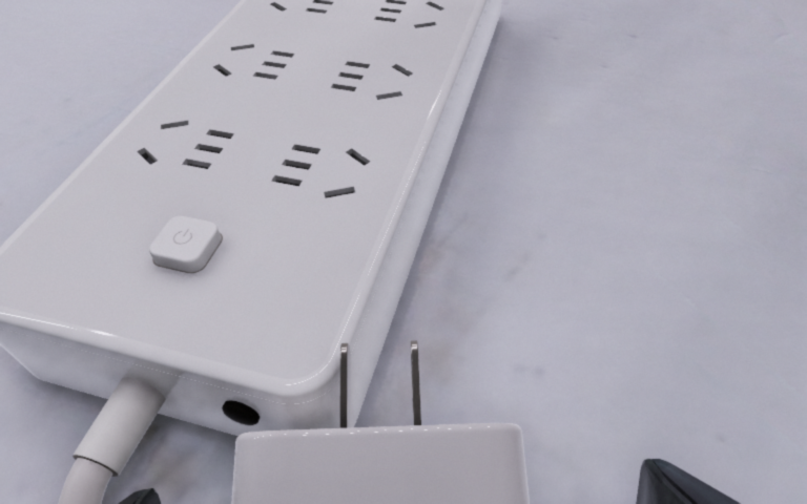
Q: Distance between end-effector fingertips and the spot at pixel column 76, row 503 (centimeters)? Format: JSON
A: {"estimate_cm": 6.2}
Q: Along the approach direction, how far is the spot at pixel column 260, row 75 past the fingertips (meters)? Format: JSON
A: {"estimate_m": 0.114}
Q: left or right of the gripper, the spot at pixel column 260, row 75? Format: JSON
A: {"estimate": "left"}
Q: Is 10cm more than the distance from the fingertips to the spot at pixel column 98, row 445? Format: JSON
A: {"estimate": true}
